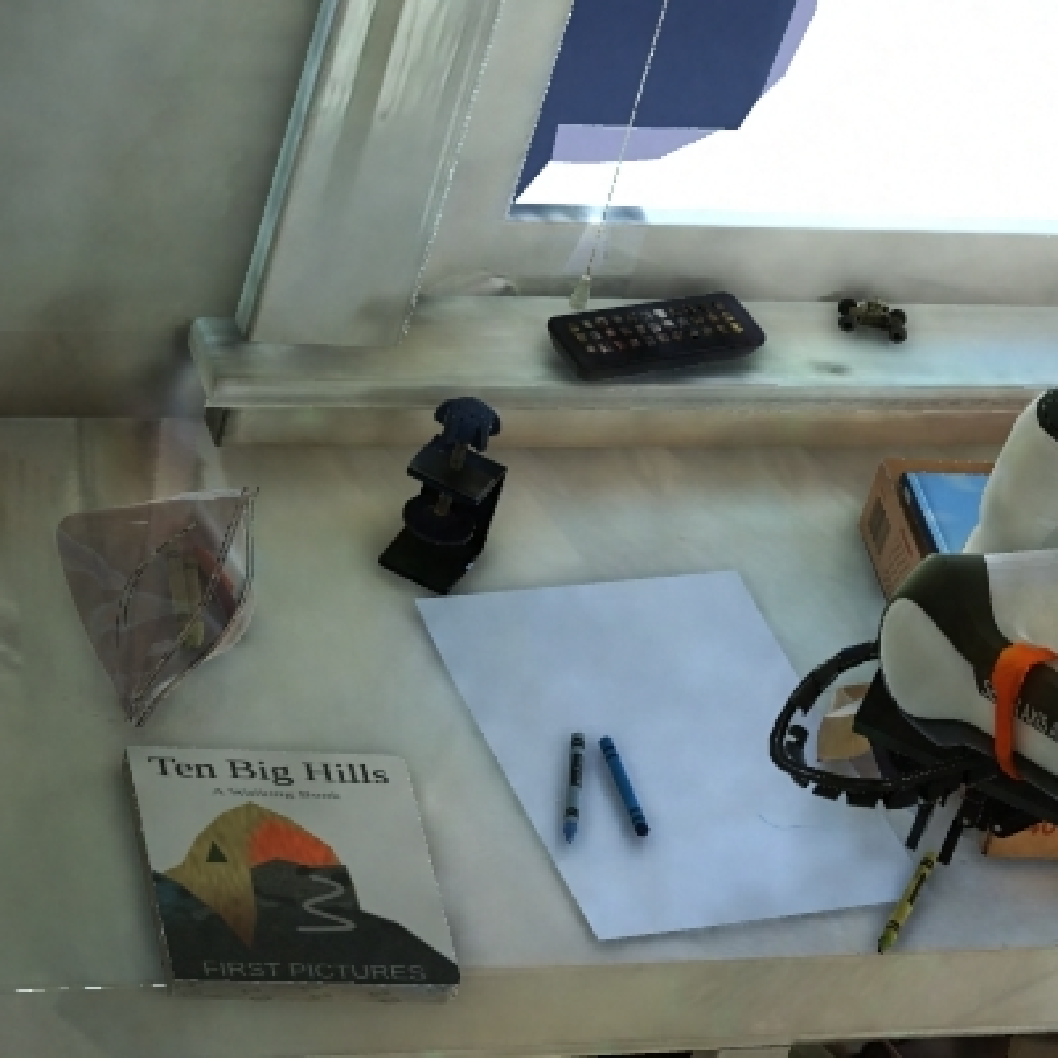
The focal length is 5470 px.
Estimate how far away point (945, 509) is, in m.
3.316
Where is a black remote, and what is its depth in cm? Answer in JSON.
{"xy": [593, 353], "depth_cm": 329.1}
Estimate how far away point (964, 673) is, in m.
2.795
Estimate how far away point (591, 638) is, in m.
3.229
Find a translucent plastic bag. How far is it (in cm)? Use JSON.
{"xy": [186, 583], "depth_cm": 308.0}
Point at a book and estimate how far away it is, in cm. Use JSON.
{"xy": [228, 921], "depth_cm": 294.7}
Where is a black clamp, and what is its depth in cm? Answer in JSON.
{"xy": [464, 495], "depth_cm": 319.0}
